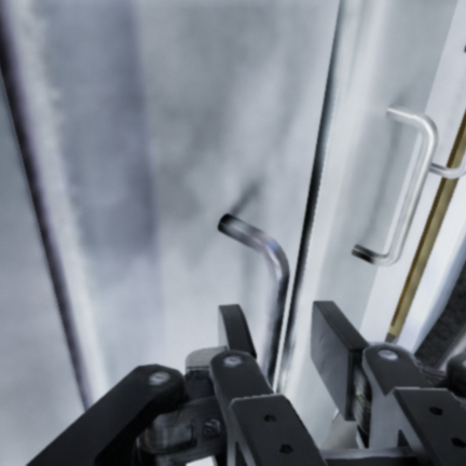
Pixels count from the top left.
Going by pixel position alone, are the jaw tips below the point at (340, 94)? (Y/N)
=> Y.
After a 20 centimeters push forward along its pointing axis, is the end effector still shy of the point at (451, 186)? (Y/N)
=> Y
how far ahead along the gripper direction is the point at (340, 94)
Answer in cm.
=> Something like 7.4 centimeters.
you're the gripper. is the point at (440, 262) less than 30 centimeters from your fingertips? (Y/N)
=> N
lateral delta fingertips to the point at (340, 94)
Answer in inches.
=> Around 1.6 inches to the right.
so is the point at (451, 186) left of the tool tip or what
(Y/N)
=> N
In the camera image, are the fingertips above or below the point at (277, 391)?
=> The fingertips appear above the point at (277, 391) in the camera image.
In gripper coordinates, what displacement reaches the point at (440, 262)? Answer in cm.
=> Move 25.9 centimeters to the right, 9.3 centimeters down and 35.4 centimeters forward.
